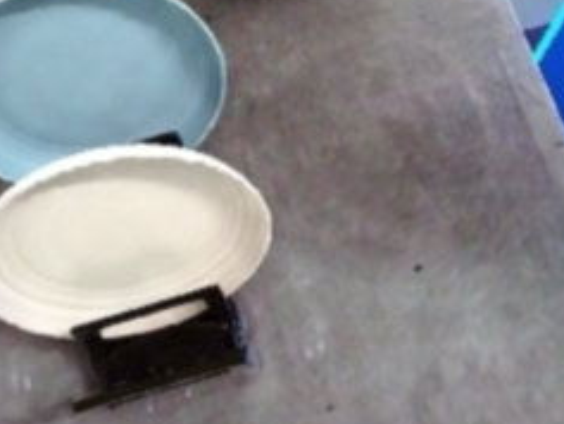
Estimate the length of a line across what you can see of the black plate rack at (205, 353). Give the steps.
Real size ≈ 11.4 cm
Edges: (90, 368), (242, 323)
Size in the image = √((242 − 90)² + (368 − 323)²) = 159 px
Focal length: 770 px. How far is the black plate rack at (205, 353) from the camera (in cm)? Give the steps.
Depth = focal length × real size / size in the image = 770 × 11.4 / 159 = 55.2 cm
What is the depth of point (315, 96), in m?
0.645
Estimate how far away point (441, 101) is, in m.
0.637
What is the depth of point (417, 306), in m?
0.586
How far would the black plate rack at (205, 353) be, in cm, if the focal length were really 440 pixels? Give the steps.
Depth = focal length × real size / size in the image = 440 × 11.4 / 159 = 31.5 cm
